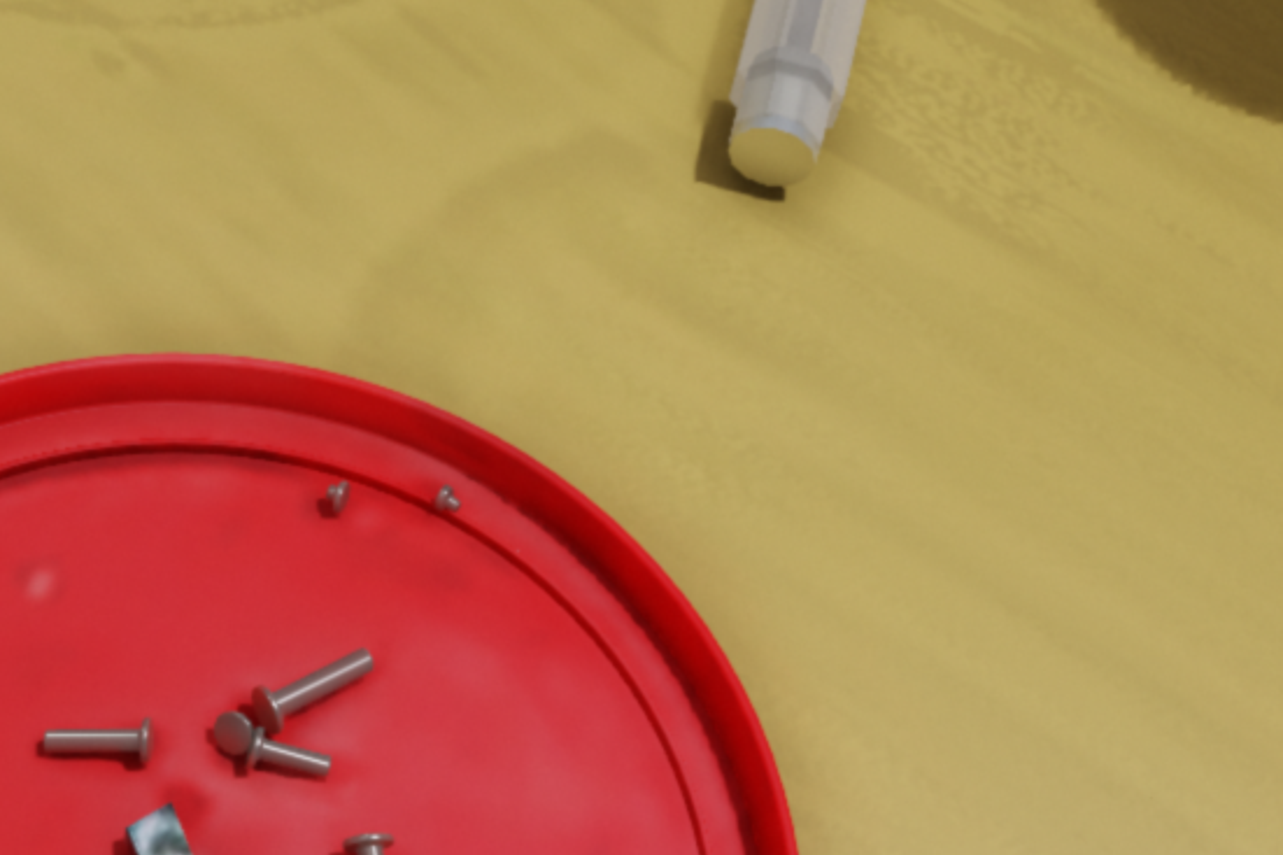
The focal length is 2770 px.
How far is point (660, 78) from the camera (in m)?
0.33
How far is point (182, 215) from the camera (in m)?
0.32
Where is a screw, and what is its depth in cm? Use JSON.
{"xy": [315, 686], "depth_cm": 28.1}
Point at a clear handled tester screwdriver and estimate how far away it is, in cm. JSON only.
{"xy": [776, 87], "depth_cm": 32.0}
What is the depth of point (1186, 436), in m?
0.32
